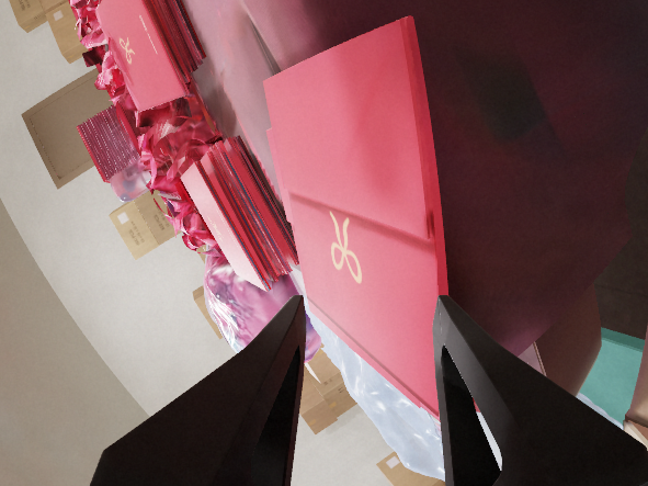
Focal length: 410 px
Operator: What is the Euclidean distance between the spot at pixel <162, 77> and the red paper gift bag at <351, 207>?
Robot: 0.292 m
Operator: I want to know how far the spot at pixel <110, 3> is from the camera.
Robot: 0.343 m
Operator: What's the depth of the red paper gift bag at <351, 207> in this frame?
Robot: 0.165 m
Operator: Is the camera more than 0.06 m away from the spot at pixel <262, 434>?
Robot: Yes
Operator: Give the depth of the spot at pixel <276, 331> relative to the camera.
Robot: 0.092 m
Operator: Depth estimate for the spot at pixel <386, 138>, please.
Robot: 0.126 m
